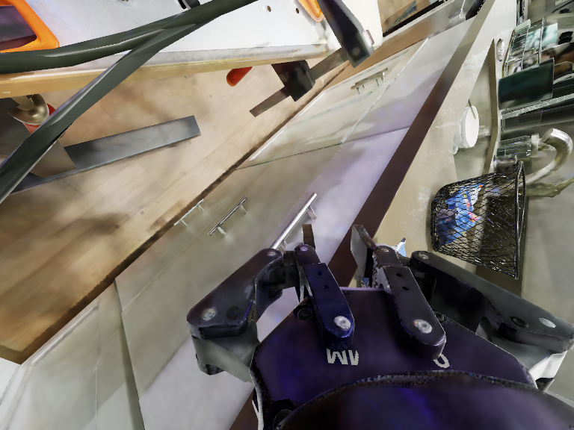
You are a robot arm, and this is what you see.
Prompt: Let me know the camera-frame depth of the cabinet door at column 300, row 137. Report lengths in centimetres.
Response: Somewhere near 84.6 centimetres.

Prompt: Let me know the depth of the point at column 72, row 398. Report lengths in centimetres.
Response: Somewhere near 37.1 centimetres.

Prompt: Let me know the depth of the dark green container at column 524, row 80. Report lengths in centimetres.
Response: Somewhere near 85.2 centimetres.

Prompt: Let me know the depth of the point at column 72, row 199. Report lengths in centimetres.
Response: Somewhere near 75.4 centimetres.

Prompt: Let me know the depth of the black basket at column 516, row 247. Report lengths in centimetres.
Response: Somewhere near 29.1 centimetres.

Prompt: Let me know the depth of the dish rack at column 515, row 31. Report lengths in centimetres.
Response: Somewhere near 122.1 centimetres.

